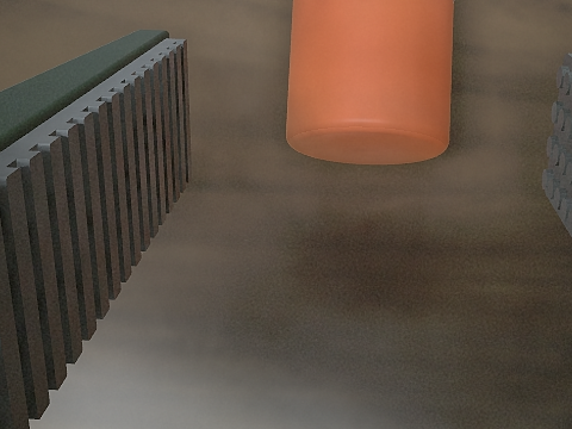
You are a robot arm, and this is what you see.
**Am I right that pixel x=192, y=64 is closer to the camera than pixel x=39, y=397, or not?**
No

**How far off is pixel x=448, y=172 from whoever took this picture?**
The range from the camera to pixel x=448, y=172 is 141 mm.

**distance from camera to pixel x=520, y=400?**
The camera sees pixel x=520, y=400 at a depth of 134 mm.

